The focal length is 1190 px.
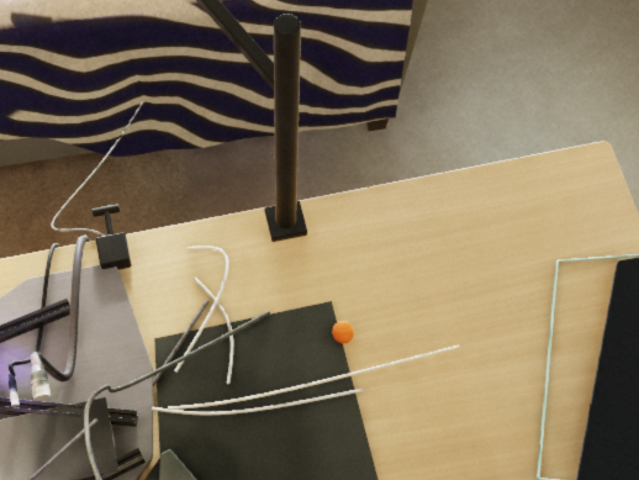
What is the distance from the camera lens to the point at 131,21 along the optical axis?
219.1cm

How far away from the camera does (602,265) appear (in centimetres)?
193.9

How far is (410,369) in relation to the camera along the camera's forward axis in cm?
185.4

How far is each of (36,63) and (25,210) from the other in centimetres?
70.4

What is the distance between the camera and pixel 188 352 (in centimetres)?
182.3

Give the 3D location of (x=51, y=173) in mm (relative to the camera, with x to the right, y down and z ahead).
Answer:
(-655, -163, 2927)

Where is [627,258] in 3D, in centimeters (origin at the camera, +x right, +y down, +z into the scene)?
(50.5, 3.0, 194.6)

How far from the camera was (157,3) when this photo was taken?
2183mm

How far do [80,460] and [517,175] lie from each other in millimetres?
851

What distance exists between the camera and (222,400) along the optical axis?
1.824 m

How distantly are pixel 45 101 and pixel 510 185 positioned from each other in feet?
3.114

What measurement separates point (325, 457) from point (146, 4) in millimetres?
911

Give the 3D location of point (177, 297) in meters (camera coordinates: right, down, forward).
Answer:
(-0.227, 0.092, 1.901)

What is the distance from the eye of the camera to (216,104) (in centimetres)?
247.9

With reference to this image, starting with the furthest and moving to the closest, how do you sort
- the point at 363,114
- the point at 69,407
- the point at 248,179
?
the point at 248,179
the point at 363,114
the point at 69,407

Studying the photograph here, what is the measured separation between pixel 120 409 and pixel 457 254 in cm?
59.2

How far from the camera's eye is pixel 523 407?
1.830m

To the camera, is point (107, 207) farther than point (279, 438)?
Yes

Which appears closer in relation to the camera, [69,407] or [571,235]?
[69,407]

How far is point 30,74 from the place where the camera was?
2281mm

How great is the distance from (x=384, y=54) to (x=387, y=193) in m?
0.537

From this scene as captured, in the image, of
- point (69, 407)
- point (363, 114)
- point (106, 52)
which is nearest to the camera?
point (69, 407)
